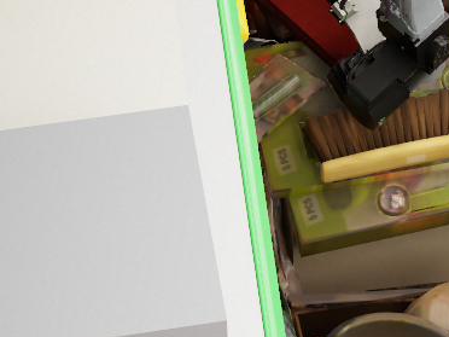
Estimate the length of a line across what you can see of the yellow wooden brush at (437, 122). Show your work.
Physical size: about 8.4 cm
Endpoints: (432, 93), (445, 158)
Size in the image = sqrt((445 - 432)^2 + (158 - 93)^2) = 66 px
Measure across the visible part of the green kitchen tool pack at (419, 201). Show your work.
Physical size: about 7.0 cm
Endpoints: (414, 175), (426, 229)
Size in the image = sqrt((426 - 414)^2 + (229 - 175)^2) = 55 px
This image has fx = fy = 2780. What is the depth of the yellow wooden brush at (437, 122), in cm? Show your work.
Distance from the camera = focal length * physical size / size in the image = 2780 * 8.4 / 66 = 353.8 cm
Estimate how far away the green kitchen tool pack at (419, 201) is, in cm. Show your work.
Distance from the camera = focal length * physical size / size in the image = 2780 * 7.0 / 55 = 353.8 cm
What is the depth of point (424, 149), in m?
3.421
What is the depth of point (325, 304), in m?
3.370
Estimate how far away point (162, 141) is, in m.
1.767
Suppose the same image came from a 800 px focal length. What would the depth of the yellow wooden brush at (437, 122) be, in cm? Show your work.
Distance from the camera = focal length * physical size / size in the image = 800 * 8.4 / 66 = 101.8 cm
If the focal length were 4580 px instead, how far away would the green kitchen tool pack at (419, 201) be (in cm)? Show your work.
Distance from the camera = focal length * physical size / size in the image = 4580 * 7.0 / 55 = 582.9 cm
